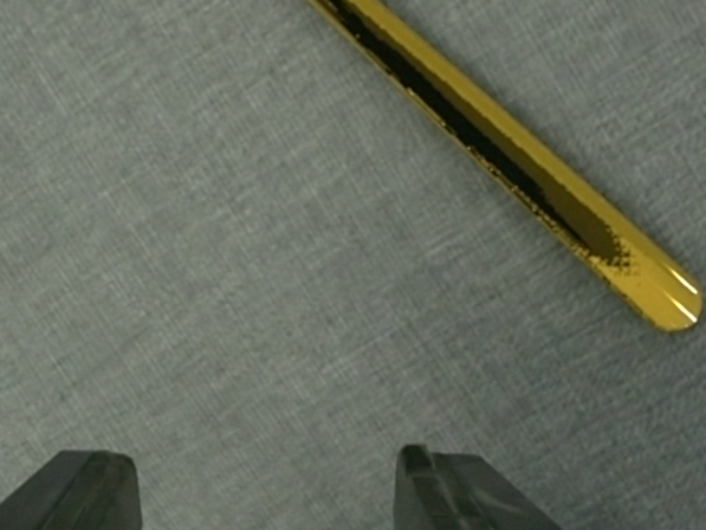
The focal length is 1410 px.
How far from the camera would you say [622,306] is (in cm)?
22.9

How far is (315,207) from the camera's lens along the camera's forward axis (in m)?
0.227

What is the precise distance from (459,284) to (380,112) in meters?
0.030

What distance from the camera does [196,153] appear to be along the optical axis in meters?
0.225

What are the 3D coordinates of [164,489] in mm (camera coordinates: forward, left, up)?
(237, 32, -38)

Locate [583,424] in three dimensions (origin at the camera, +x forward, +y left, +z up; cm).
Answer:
(23.4, -3.8, -2.6)

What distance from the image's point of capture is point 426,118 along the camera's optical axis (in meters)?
0.224

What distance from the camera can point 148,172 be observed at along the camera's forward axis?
0.226 metres

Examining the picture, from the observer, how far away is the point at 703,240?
227 mm

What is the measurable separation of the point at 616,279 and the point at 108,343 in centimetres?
8.3

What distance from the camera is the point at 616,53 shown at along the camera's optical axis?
8.71 inches

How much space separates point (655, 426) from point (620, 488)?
12 mm

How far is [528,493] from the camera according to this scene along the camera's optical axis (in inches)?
9.30

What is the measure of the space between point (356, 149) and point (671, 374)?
6.3 cm

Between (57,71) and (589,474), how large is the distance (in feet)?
0.358

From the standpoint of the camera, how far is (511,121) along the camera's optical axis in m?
0.218

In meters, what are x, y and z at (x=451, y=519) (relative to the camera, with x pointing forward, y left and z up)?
(0.124, -0.009, -0.023)
